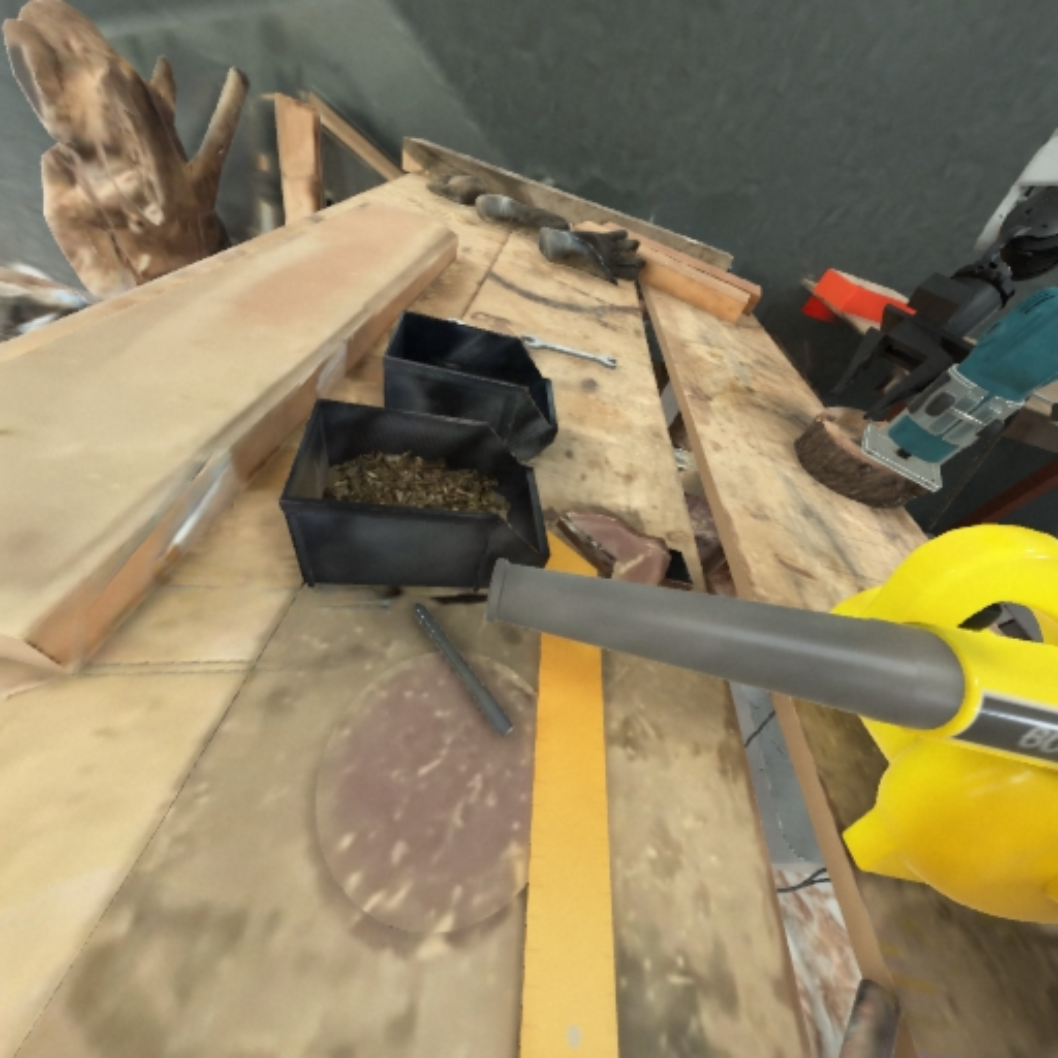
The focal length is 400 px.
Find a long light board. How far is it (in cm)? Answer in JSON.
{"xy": [172, 434], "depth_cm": 23.8}
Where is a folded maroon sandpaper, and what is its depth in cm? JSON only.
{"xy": [608, 534], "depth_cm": 32.0}
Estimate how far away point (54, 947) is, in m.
0.139
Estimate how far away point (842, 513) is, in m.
0.465
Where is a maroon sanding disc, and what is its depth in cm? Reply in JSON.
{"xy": [387, 773], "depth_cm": 19.4}
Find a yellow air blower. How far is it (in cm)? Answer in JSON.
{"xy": [920, 670], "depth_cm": 13.9}
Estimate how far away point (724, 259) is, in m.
1.096
